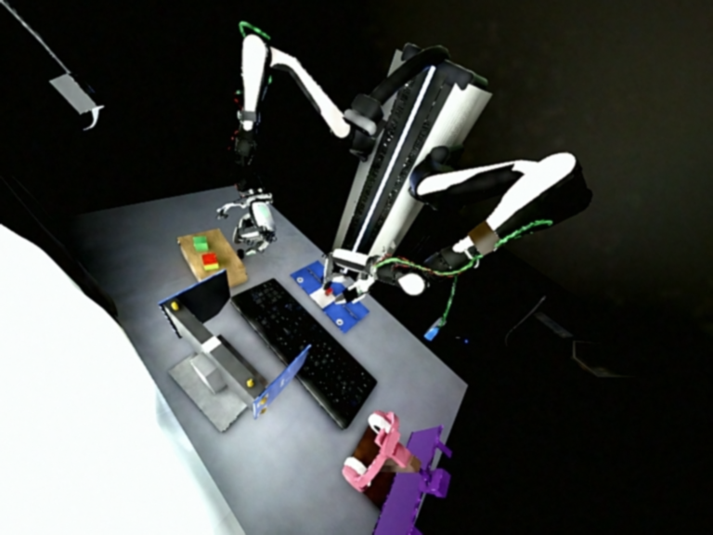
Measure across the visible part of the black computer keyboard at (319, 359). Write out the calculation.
True size ~ 44.4 cm
Edge pixels: (254, 286), (361, 407)
Size in the image = sqrt((361 - 254)**2 + (407 - 286)**2) = 162 px
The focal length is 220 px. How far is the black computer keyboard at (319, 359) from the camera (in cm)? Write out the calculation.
Distance = focal length * true size / size in the image = 220 * 44.4 / 162 = 60.3 cm
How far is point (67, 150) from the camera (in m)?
0.70
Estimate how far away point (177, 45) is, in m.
0.75
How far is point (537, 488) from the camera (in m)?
0.84
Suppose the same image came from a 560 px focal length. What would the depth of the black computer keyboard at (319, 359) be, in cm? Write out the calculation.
Distance = focal length * true size / size in the image = 560 * 44.4 / 162 = 153.5 cm
